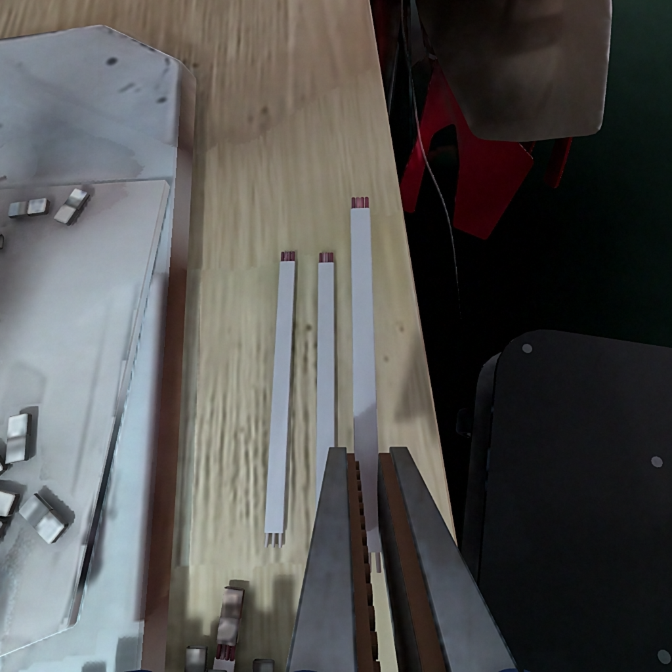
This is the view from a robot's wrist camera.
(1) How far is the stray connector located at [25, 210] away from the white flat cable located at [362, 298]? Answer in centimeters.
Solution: 14.2
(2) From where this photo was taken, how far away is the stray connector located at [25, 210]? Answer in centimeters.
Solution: 15.5
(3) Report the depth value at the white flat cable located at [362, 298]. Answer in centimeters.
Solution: 11.9
